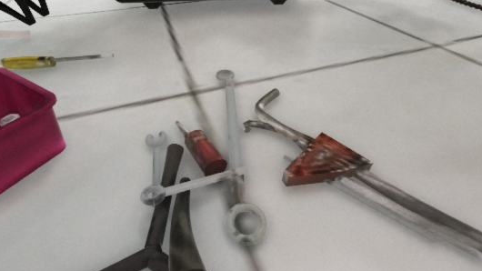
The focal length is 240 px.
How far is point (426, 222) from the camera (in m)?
0.182
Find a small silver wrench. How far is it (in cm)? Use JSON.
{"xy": [182, 188], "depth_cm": 19.7}
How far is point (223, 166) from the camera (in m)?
0.223
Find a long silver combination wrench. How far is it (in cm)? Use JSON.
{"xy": [239, 183], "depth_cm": 21.4}
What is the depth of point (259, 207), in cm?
19.5
